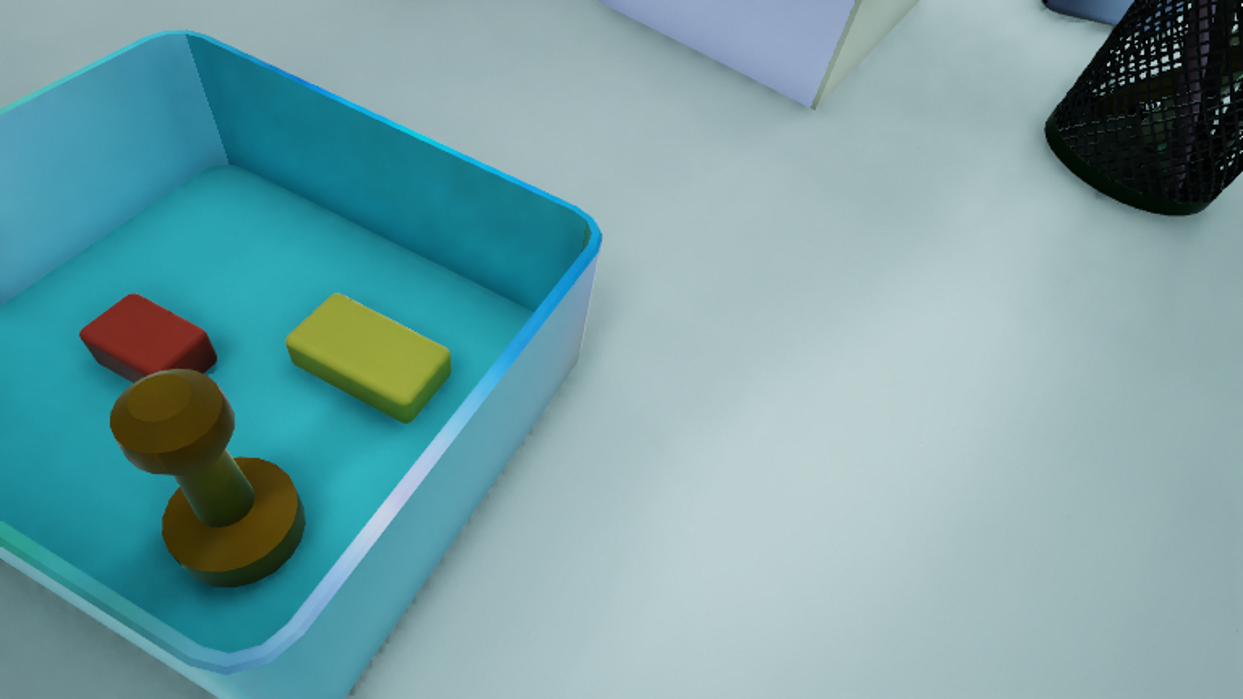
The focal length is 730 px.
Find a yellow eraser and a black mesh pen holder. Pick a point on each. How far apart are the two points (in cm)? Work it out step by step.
Yellow eraser: pixel (379, 363), depth ≈ 19.4 cm
Black mesh pen holder: pixel (1119, 157), depth ≈ 31.3 cm
Offset across the image ≈ 29.2 cm
Depth offset = 31.3 − 19.4 = 11.9 cm
Straight-line distance = √(offset across the image² + depth offset²) = √(29.2² + 11.9²) = 31.5 cm
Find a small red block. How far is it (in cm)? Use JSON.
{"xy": [130, 345], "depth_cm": 18.3}
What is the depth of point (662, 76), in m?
0.327
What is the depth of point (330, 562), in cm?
17.3
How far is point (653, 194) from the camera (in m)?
0.277
